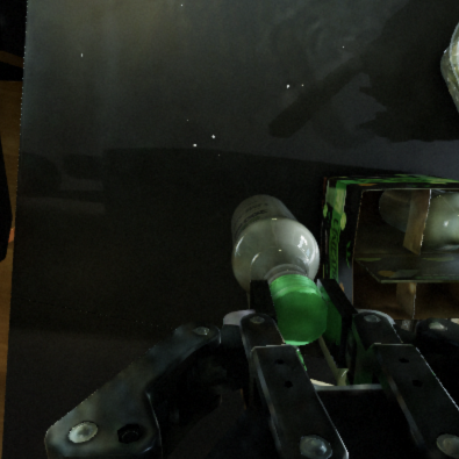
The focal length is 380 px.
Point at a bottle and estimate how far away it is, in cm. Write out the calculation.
Location: (286, 241)
Opposite edges: (232, 247), (312, 234)
Span in pixels = √((312 − 232)² + (247 − 234)²) = 81 px
Real span ≈ 4.5 cm
Depth = focal length × real span ÷ span in pixels = 380 × 4.5 ÷ 81 = 21.1 cm
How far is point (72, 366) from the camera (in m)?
0.473
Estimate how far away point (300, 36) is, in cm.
36.1
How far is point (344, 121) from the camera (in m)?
0.385
